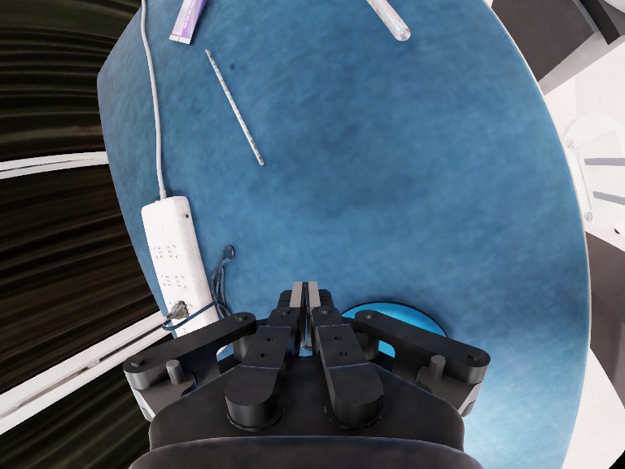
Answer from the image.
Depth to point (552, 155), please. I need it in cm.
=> 15.6
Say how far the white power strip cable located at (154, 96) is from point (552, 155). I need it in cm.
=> 47.8
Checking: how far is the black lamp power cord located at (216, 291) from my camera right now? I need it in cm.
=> 33.4
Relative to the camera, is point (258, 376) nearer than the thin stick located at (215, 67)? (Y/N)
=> Y
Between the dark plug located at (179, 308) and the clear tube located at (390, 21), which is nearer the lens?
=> clear tube
